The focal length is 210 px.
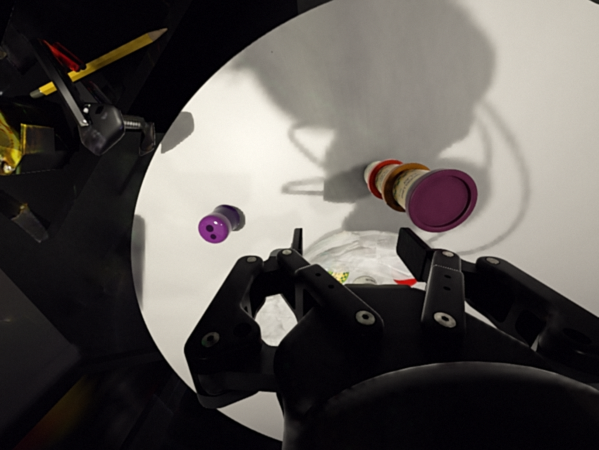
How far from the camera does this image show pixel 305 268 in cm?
9.6

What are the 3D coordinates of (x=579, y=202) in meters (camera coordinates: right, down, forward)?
(0.423, -0.034, 0.324)

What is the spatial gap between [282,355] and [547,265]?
521 millimetres

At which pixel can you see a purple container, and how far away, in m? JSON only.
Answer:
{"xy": [220, 208], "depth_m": 0.334}

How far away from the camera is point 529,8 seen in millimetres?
246

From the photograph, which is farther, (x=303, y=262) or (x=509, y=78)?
(x=509, y=78)

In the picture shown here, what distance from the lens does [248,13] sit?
0.494 metres

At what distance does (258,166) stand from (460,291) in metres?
0.296

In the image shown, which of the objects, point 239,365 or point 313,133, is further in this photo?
point 313,133

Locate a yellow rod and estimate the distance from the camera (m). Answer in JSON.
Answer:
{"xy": [100, 60], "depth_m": 0.229}

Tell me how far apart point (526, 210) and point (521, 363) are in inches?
15.66

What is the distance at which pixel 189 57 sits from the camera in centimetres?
44.6

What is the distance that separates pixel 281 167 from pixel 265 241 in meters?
0.129

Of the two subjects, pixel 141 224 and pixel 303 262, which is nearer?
pixel 303 262

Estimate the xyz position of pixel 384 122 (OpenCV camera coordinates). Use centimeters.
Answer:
(11.7, -14.1, 29.6)

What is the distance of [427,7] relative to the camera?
0.820 ft

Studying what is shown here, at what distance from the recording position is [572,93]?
274mm

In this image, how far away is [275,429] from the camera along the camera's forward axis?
0.581 m

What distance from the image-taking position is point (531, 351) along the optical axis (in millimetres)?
66
